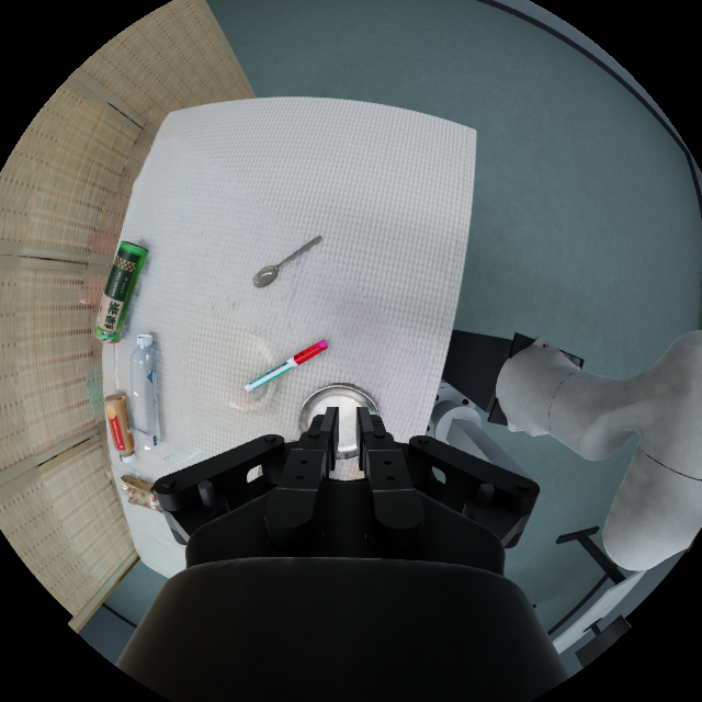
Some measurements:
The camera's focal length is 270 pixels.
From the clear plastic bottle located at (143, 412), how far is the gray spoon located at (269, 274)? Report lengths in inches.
Roughly 14.1 inches in a straight line.

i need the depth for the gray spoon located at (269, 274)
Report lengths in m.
The depth is 0.419 metres.

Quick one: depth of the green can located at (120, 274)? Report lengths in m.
Its depth is about 0.361 metres.

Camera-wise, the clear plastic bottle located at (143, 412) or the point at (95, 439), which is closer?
It looks like the clear plastic bottle located at (143, 412) is nearer.

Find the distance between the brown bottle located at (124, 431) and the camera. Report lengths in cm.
It's 43.0 centimetres away.

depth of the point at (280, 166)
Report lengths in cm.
Roughly 39.3 centimetres from the viewpoint.

